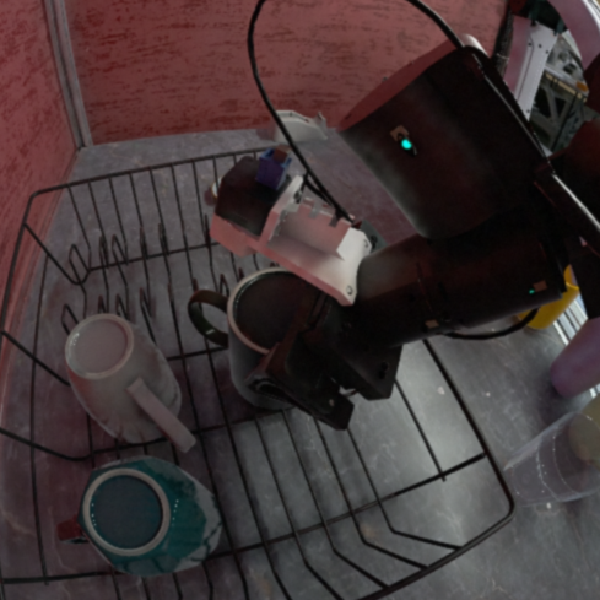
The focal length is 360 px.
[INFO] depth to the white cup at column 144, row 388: 21.9cm
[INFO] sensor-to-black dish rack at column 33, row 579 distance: 14.1cm
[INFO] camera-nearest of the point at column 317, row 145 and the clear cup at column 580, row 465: The clear cup at column 580, row 465
